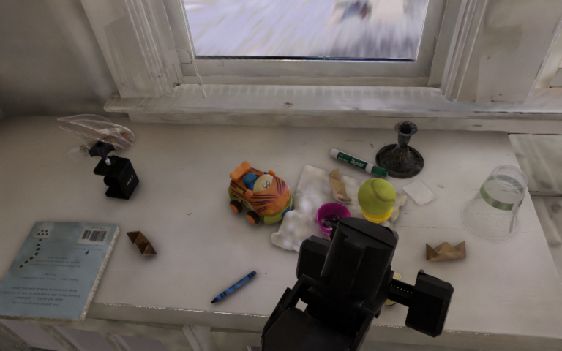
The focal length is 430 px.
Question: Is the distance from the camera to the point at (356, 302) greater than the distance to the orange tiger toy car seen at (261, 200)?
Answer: No.

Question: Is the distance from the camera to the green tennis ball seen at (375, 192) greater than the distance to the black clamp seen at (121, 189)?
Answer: No.

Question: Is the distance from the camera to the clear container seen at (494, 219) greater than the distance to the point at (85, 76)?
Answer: No.

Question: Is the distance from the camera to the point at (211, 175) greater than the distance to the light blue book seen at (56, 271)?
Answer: Yes.

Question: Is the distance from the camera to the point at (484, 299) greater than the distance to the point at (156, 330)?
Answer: No.

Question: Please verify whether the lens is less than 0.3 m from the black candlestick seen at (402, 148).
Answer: No.

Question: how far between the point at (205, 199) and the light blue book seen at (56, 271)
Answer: 0.278 m.

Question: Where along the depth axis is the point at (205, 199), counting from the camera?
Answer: 0.822 m.

